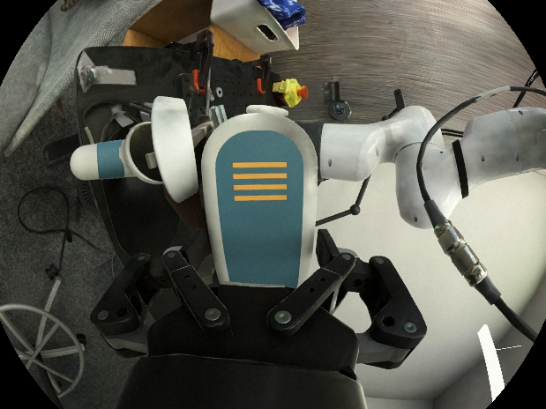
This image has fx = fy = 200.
Of the white basket at column 242, row 17 and the point at column 258, row 152, which one is farther from the camera?
Answer:
The white basket at column 242, row 17
what is distance of the clamp at column 205, row 40 to the camera
Answer:
232 millimetres
Who's farther from the camera here, the point at column 233, row 321 or the point at column 239, row 244?
Answer:
The point at column 239, row 244
